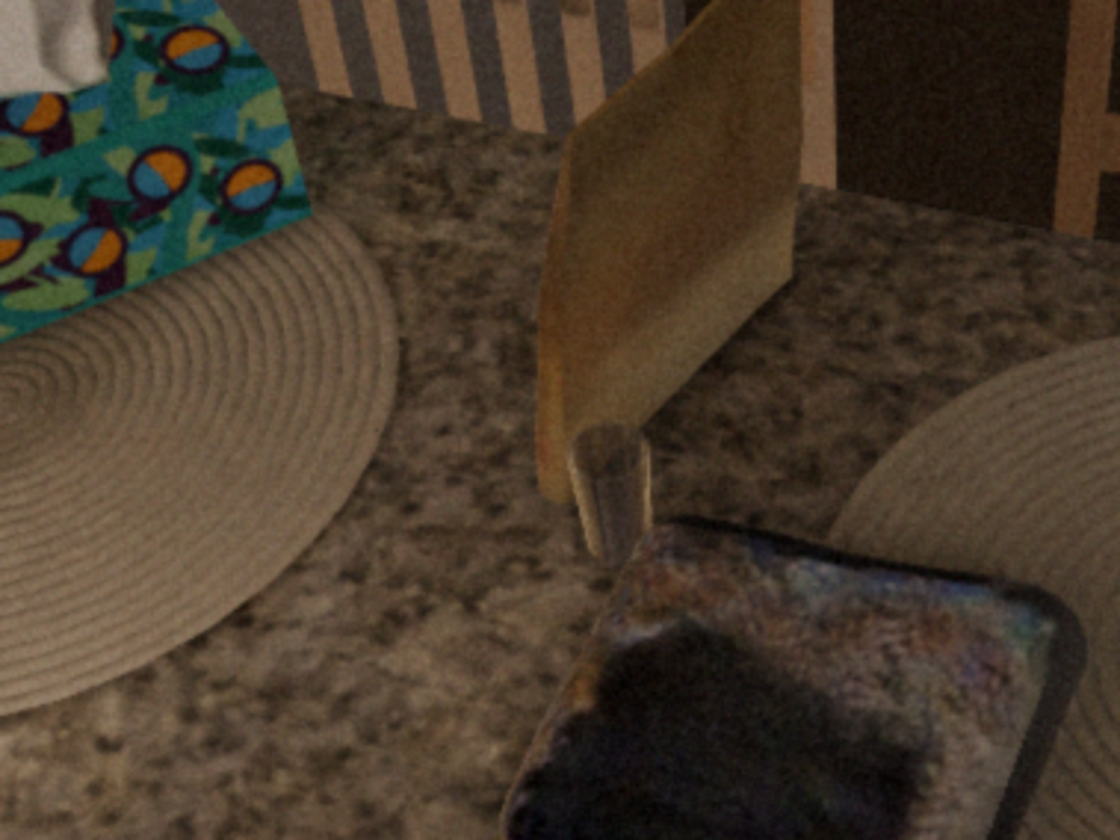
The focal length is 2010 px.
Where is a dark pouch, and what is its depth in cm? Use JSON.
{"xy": [743, 693], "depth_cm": 70.7}
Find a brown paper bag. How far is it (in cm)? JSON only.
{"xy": [698, 246], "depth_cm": 83.4}
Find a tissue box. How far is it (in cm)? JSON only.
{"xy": [4, 187], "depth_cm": 88.0}
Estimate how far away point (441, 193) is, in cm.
99.0
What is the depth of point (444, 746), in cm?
76.1
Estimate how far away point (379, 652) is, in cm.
79.4
